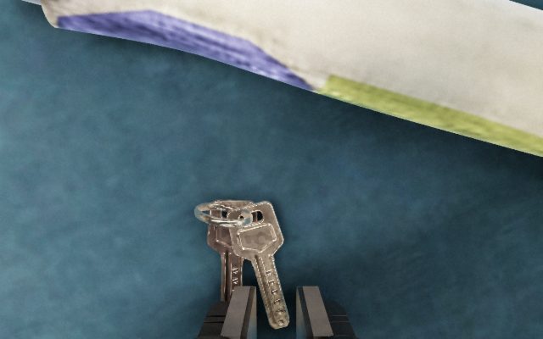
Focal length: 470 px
How far off is the silver keys at [250, 232] from whoever took this picture (millimetres)? Number only.

152

How far off is pixel [116, 178] from whoever took this picture (millimetres)? Number only.

153

How far off is pixel [159, 112] from whoever took this picture (millimetres)? Number only.

150

